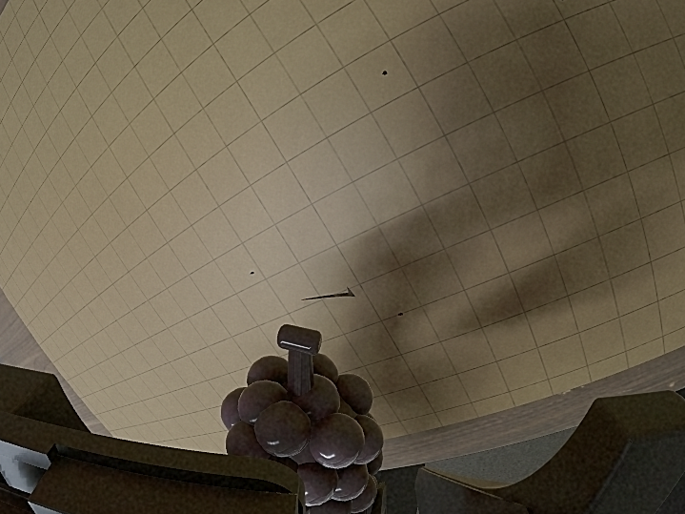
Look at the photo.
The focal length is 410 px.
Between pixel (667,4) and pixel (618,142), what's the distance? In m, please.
0.076
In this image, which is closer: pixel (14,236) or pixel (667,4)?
pixel (667,4)
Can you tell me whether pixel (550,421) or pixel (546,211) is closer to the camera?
pixel (546,211)
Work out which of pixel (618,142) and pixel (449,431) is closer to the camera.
pixel (618,142)
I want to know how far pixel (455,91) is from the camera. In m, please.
0.171
